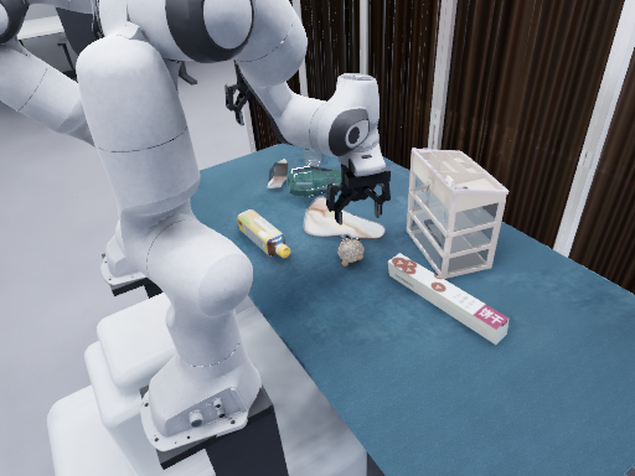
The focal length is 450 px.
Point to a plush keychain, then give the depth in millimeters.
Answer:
(350, 251), 1134 millimeters

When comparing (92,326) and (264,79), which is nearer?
(264,79)

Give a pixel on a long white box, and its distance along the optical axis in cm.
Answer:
[404, 274], 106.1 cm

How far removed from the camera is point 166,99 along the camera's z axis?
0.510 m

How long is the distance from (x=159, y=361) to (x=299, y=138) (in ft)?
1.753

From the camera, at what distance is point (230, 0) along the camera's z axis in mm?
463

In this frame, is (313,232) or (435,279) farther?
(313,232)

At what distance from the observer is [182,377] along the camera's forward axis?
766 mm

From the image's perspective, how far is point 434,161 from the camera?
106.7 centimetres

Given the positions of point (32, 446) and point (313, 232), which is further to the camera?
point (32, 446)

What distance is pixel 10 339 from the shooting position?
6.625 feet

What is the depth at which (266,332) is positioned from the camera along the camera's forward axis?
146.3 centimetres

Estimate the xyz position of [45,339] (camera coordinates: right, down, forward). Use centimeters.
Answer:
(-120.6, 44.8, 200.5)

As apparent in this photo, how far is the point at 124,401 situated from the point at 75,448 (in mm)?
416

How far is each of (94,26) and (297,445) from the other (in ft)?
3.310

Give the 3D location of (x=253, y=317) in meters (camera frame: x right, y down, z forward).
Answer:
(-0.212, 0.265, 1.499)

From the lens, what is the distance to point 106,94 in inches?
18.76

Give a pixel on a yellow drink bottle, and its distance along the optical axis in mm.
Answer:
[246,220], 1256 mm

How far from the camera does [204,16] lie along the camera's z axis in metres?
0.454

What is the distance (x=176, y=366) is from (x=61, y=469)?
65.9 cm
